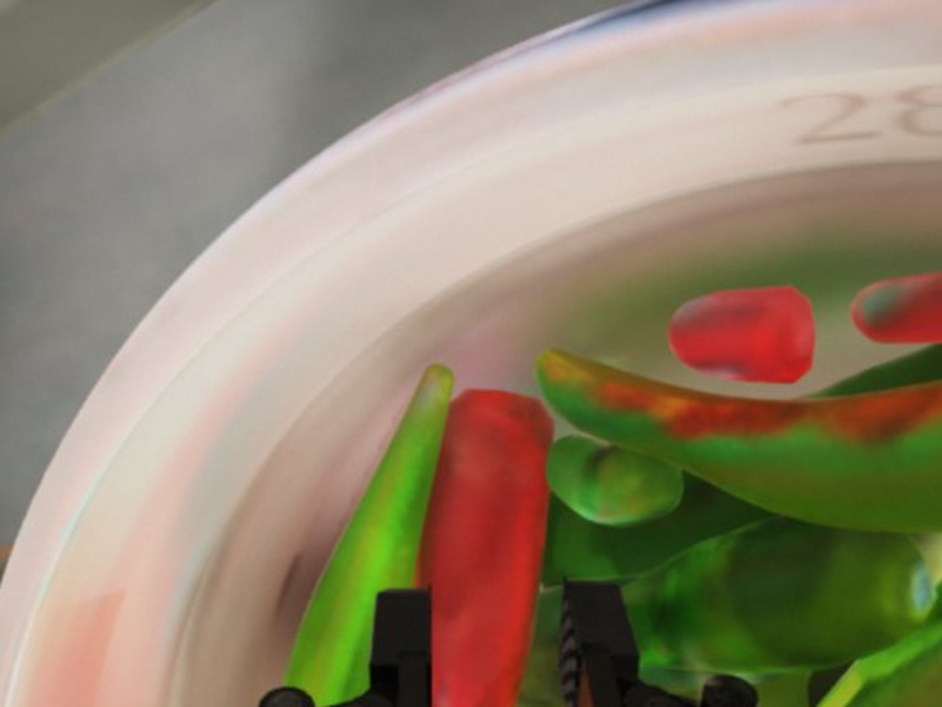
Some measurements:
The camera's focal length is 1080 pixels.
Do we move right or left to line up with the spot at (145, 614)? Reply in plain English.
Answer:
Compared with the jaws, the spot at (145, 614) is off to the left.
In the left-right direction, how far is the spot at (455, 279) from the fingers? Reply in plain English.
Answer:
The lateral shift required before the jaws line up with the spot at (455, 279) is 0.7 centimeters left.
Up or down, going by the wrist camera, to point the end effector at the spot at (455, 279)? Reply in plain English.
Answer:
Pointing the TCP at the spot at (455, 279) means moving it in the image up.
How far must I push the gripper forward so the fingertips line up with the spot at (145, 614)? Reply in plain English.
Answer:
Moving straight along its axis, the tool tip reaches the level of the spot at (145, 614) after 0.5 centimeters.
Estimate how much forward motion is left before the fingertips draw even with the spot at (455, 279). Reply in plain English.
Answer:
The gripper's remaining advance to be level with the spot at (455, 279) is 0.7 centimeters.
